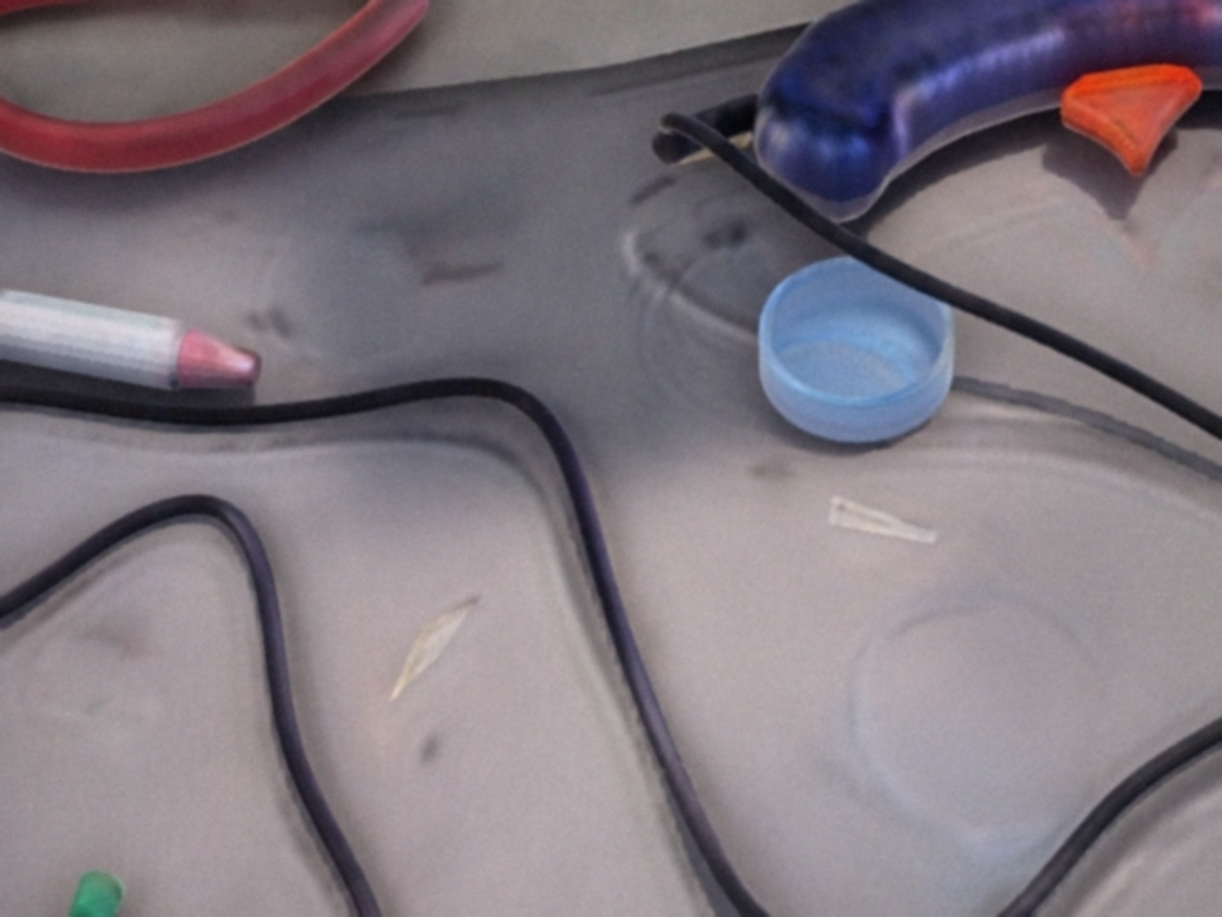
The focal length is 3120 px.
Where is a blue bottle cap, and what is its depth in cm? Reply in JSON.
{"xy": [892, 350], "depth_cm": 52.4}
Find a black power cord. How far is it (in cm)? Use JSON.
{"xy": [415, 394], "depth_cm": 52.0}
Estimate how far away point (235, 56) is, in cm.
57.1
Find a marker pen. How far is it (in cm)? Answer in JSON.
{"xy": [52, 331], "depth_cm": 52.3}
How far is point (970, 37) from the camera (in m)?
0.537
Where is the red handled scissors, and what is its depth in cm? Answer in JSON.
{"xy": [126, 149], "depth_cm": 54.5}
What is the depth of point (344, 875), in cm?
46.4
